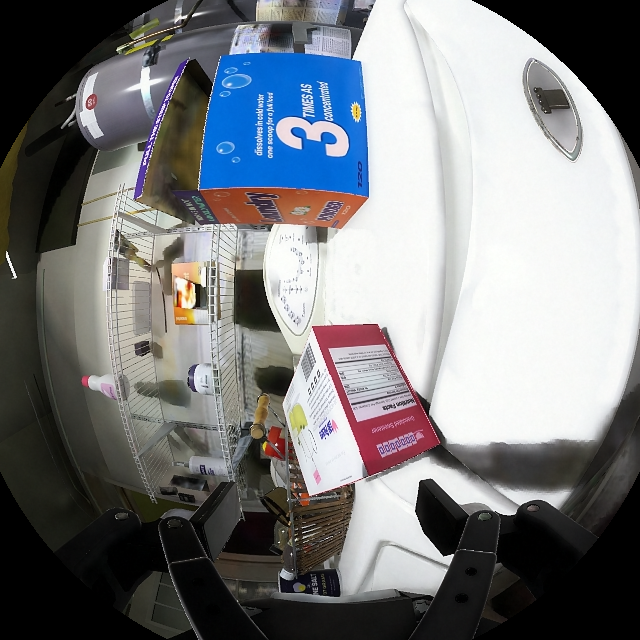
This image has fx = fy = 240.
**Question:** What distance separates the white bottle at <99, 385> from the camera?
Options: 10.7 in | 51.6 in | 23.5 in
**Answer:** 23.5 in

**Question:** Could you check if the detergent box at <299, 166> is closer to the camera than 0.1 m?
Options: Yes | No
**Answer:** No

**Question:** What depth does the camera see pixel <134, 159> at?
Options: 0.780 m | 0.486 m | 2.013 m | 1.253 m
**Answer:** 0.780 m

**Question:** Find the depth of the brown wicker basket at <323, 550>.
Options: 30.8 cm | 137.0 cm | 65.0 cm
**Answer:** 30.8 cm

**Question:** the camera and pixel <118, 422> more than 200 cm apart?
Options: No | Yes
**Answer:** No

